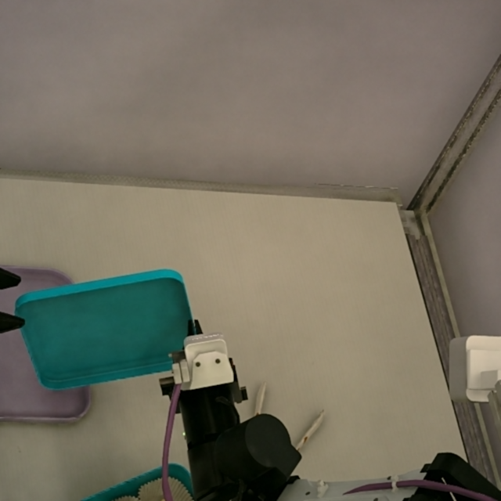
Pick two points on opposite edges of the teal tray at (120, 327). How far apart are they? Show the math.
True span ≈ 18.4 cm
Endpoints: (25, 344), (191, 315)
Apparent span = √((191 - 25)² + (344 - 315)²) = 169 px
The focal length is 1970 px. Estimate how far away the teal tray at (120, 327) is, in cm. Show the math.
Distance from the camera = focal length × true span / apparent span = 1970 × 18.4 / 169 = 214.5 cm
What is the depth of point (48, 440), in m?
2.293
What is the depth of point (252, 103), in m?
2.530
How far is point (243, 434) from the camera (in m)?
1.955
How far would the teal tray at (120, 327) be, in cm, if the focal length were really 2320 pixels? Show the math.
Distance from the camera = focal length × true span / apparent span = 2320 × 18.4 / 169 = 252.6 cm
